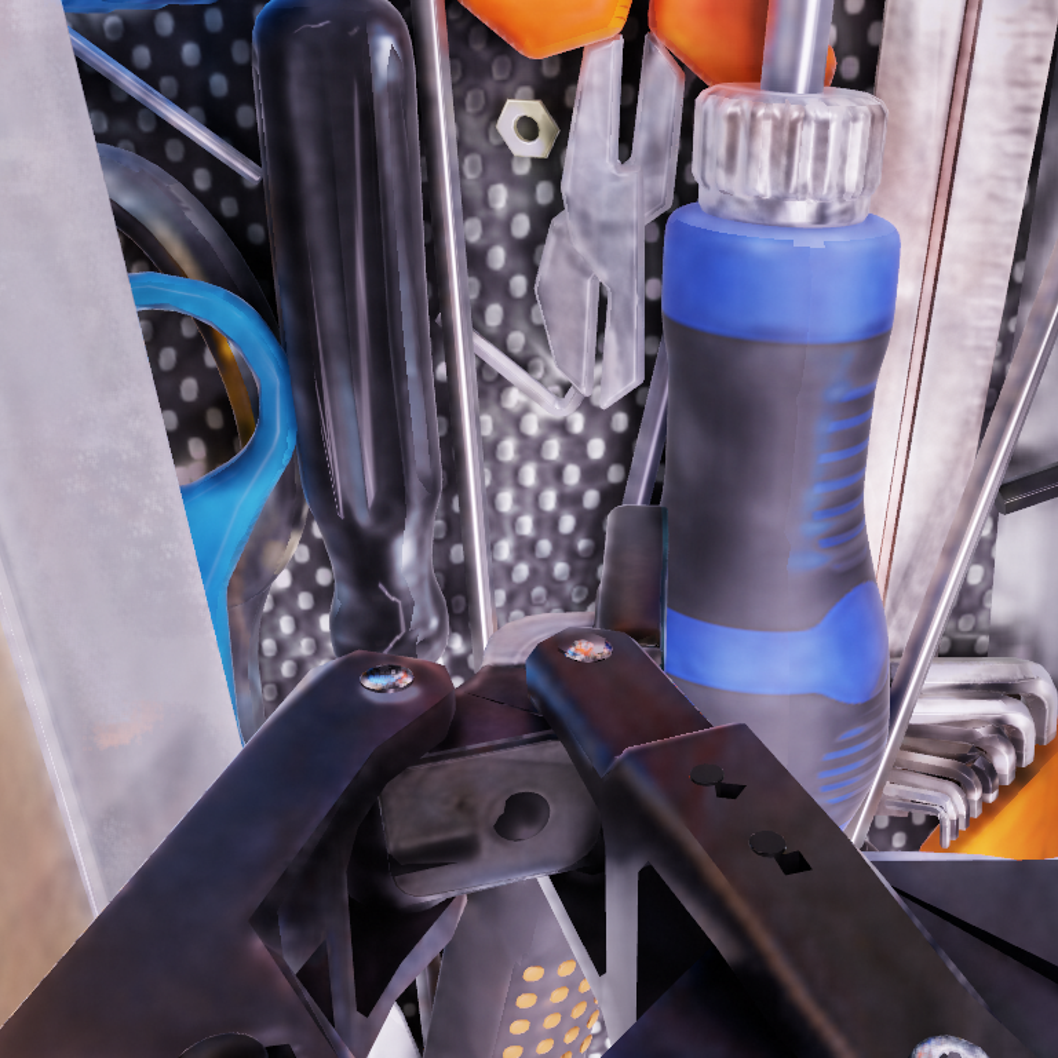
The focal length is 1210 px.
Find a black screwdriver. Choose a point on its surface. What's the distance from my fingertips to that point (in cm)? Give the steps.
Where the fingertips would meet: pixel (861, 569), depth ~ 16.6 cm
Black screwdriver: pixel (342, 200), depth ~ 16.8 cm
Forward = object depth - fingertip depth = 16.8 - 16.6 = 0.2 cm
Right of the fingertips ~ -7.1 cm
Down from the fingertips ~ -5.1 cm
Distance = sqrt(forward**2 + right**2 + down**2) = sqrt(0.2**2 + (-7.1)**2 + (-5.1)**2) = 8.7 cm
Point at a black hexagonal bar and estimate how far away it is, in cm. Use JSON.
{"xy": [1014, 495], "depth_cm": 20.3}
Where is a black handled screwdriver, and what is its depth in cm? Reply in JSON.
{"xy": [437, 59], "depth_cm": 17.2}
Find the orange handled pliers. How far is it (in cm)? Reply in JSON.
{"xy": [701, 39], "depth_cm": 16.9}
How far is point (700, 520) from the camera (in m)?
0.177
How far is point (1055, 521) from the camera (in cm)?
21.4
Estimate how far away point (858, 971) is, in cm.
7.3
